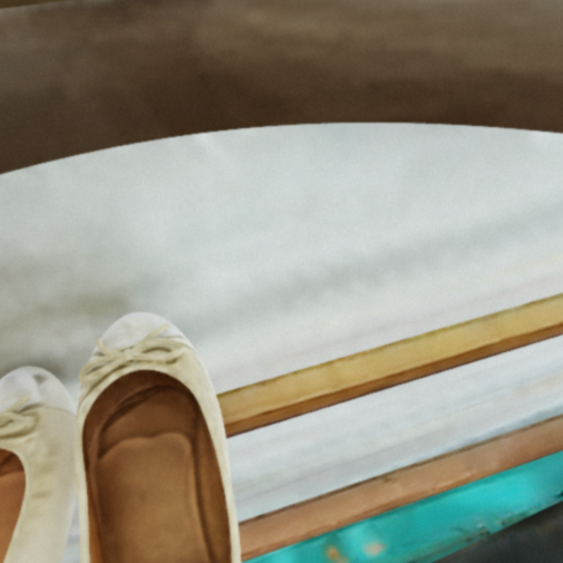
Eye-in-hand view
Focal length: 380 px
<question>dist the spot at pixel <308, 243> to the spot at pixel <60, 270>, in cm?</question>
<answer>17.6 cm</answer>
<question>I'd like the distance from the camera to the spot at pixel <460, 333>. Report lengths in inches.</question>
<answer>11.8 in</answer>
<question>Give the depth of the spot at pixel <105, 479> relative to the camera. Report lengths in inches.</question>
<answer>7.0 in</answer>
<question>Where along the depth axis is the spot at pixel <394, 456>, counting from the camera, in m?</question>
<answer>0.625 m</answer>
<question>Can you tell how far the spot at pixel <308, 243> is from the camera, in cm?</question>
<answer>30.1 cm</answer>
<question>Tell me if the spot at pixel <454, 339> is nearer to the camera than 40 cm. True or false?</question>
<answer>true</answer>
